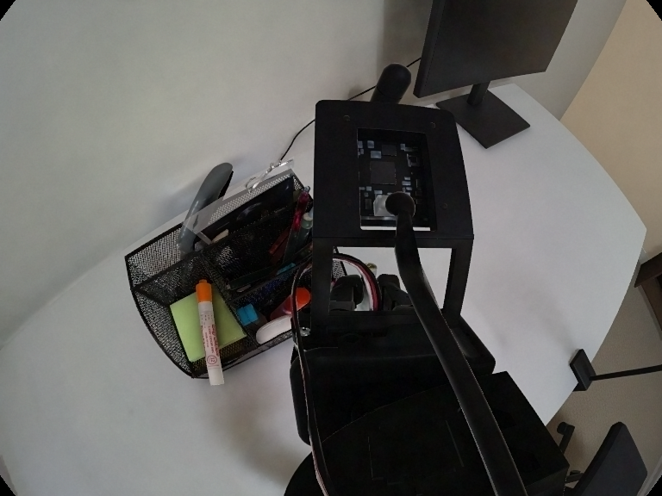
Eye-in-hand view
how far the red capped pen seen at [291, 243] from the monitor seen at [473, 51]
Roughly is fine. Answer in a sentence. A string stretched from the red capped pen seen at [291, 243] to the monitor seen at [473, 51] would measure 0.42 m.
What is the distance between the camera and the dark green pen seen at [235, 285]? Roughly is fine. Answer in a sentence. From where the picture was taken, the dark green pen seen at [235, 285] is about 0.30 m away.
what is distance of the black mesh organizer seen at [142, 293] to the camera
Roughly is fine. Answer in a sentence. The estimated depth of the black mesh organizer seen at [142, 293] from the camera is 0.25 m.
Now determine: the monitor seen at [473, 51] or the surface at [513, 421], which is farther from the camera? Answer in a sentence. Of the monitor seen at [473, 51] and the surface at [513, 421], the one with the larger depth is the monitor seen at [473, 51].
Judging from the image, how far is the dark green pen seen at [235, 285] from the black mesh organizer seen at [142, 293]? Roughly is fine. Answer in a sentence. The direct distance between the dark green pen seen at [235, 285] and the black mesh organizer seen at [142, 293] works out to 0.11 m.
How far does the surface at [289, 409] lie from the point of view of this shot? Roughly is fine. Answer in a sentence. The camera sees the surface at [289, 409] at a depth of 0.30 m.
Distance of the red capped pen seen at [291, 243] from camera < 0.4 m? yes
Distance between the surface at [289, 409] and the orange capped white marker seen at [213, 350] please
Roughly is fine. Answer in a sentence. The real-world distance between the surface at [289, 409] and the orange capped white marker seen at [213, 350] is approximately 0.12 m.
